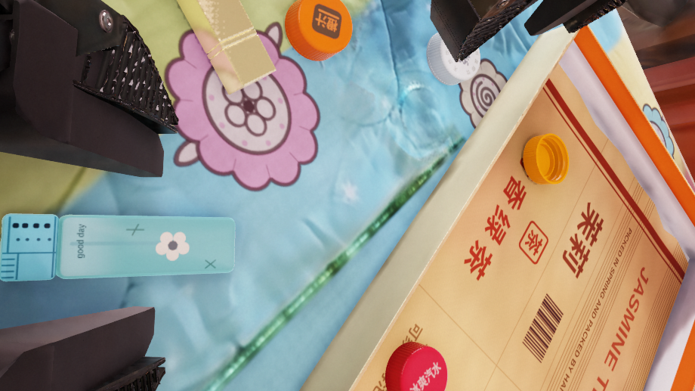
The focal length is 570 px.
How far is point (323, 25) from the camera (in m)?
0.265
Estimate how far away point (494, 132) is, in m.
0.312
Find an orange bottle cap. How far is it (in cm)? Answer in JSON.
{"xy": [323, 28], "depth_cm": 26.5}
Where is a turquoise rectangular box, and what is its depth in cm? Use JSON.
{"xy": [205, 242], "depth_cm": 22.6}
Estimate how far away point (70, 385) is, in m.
0.130
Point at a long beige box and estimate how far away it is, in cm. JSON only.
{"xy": [242, 54], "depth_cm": 23.5}
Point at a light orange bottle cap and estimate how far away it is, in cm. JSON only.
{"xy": [537, 156], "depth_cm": 35.3}
